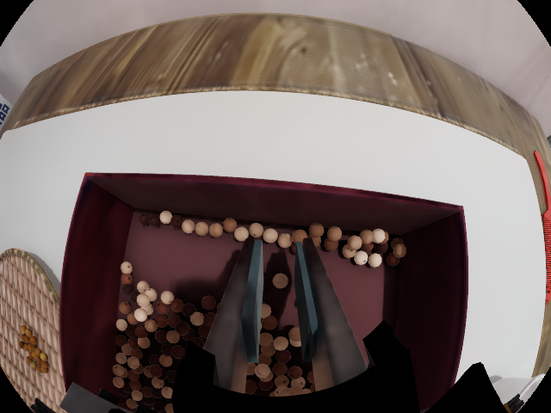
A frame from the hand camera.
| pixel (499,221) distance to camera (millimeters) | 120 |
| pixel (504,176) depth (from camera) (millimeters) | 133 |
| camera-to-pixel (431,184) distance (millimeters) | 131 |
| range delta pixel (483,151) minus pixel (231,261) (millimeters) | 25 |
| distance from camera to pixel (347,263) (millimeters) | 115 |
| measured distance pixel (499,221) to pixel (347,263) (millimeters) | 159 |
